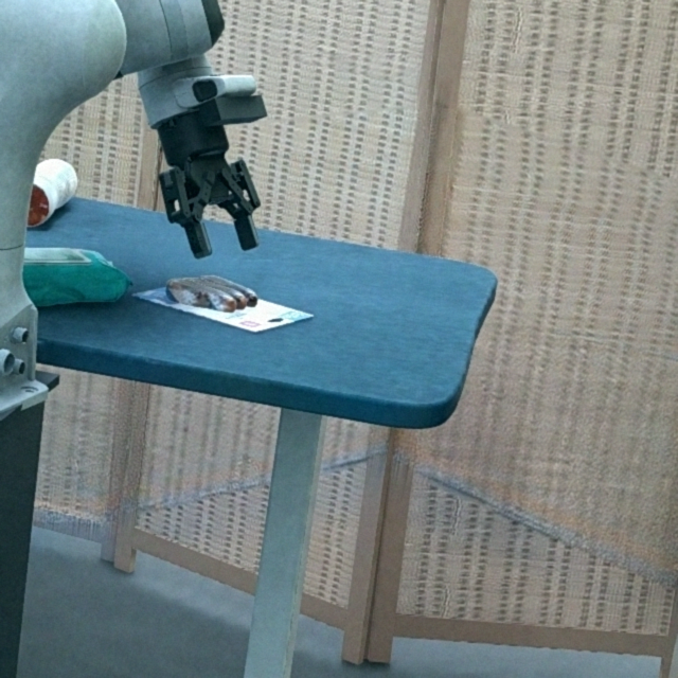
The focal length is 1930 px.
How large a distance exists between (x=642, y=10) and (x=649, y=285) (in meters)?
0.428

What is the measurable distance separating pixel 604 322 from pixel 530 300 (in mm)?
125

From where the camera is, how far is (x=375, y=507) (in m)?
3.042

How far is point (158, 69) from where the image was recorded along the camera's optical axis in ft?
7.149

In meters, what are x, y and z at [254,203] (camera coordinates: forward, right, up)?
(2.260, -0.099, 0.158)

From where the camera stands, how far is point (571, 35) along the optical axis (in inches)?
113.58

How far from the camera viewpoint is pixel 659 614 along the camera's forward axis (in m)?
3.164

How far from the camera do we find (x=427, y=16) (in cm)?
288.1

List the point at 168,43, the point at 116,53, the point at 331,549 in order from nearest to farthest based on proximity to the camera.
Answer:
the point at 116,53, the point at 168,43, the point at 331,549

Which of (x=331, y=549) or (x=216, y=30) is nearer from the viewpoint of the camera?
(x=216, y=30)

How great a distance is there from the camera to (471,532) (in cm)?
308.3

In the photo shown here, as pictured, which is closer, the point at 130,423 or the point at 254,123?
the point at 254,123

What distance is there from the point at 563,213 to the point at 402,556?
60.4cm

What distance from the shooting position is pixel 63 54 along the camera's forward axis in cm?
166.1

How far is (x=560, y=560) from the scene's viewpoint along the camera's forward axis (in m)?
3.116

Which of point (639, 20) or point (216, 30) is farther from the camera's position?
point (639, 20)

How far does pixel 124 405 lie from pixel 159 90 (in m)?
1.191

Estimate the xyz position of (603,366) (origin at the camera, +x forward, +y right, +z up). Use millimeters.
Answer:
(3034, 416, -43)

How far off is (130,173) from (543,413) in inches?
31.10

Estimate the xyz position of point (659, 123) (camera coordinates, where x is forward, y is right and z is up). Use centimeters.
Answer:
(293.9, 48.9, 32.9)

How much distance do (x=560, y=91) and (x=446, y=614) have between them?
2.825 feet

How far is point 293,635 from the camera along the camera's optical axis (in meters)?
2.427

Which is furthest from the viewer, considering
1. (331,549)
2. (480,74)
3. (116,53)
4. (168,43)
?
(331,549)
